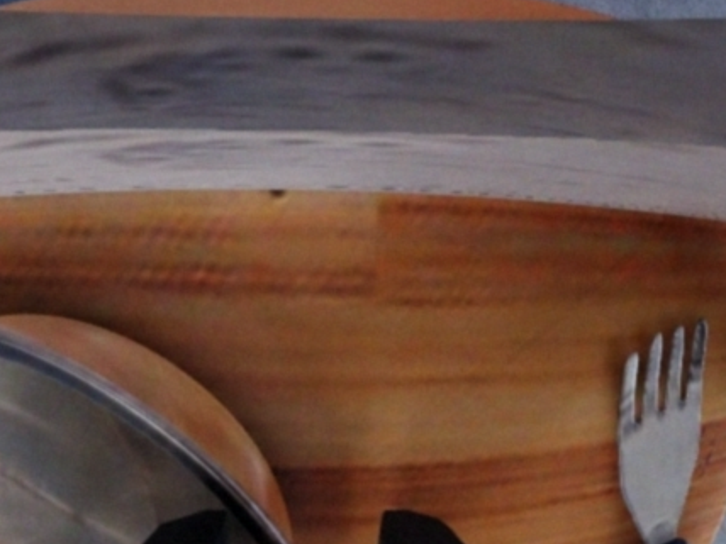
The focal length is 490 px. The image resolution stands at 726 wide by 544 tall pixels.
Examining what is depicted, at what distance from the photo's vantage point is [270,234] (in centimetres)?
7.8

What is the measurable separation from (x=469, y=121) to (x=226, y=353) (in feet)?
0.199

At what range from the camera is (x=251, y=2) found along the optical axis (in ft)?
0.238

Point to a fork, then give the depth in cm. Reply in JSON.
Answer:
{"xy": [669, 458], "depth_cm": 9.5}

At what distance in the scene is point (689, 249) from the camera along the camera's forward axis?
9.1cm

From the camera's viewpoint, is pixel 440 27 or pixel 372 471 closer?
pixel 440 27

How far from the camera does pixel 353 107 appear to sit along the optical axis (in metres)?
0.031

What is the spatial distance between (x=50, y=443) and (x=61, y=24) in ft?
0.298

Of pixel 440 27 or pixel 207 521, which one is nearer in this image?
pixel 440 27

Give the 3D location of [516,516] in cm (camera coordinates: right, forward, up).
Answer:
(3.5, 9.3, -5.2)

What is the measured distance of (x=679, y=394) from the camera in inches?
3.69

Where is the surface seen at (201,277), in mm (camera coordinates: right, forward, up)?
(-27, 78, -1)

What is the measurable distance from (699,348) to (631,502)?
0.125ft

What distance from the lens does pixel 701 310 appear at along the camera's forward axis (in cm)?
9.3

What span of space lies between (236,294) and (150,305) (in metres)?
0.015

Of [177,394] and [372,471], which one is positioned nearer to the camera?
[177,394]

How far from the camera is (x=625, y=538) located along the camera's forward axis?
3.94 inches

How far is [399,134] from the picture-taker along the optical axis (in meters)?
0.018
